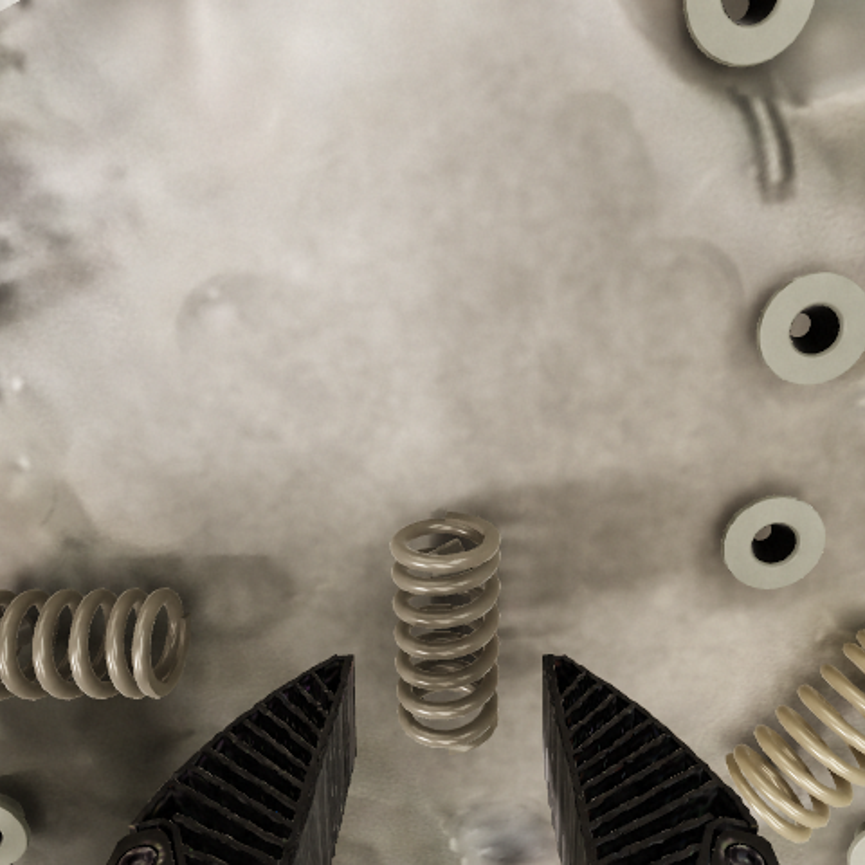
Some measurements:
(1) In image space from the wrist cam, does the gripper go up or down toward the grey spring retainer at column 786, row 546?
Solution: up
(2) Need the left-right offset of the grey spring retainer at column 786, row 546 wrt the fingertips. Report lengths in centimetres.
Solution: 8.4 cm to the right
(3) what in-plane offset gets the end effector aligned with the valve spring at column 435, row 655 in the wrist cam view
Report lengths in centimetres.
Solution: 0.3 cm to the left, 0.4 cm up
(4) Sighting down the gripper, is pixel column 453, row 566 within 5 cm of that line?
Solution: yes
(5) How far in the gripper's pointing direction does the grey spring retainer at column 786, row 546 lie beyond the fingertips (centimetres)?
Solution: roughly 3.2 cm
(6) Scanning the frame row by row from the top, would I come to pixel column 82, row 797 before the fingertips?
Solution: no
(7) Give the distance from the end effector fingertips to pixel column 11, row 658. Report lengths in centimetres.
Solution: roughly 10.1 cm
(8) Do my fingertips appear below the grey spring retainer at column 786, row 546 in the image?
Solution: yes
